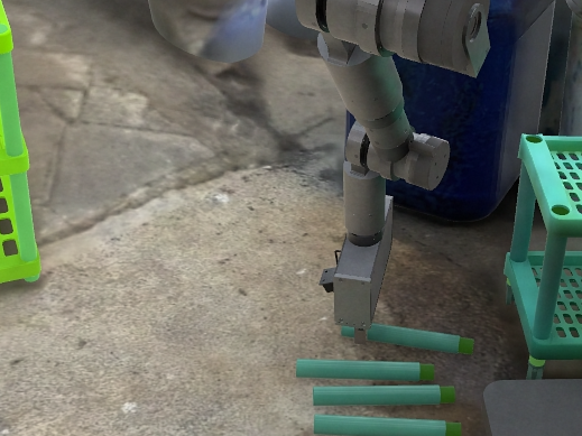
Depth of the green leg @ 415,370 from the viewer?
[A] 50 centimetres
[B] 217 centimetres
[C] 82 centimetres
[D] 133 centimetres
D

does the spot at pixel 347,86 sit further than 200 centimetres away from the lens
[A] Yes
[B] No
B

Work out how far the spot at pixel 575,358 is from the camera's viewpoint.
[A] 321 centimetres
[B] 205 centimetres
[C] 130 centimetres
C

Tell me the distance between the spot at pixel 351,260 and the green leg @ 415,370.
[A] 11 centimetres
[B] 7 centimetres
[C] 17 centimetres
C

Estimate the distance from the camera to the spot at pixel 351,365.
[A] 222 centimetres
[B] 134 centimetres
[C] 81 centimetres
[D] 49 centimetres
B

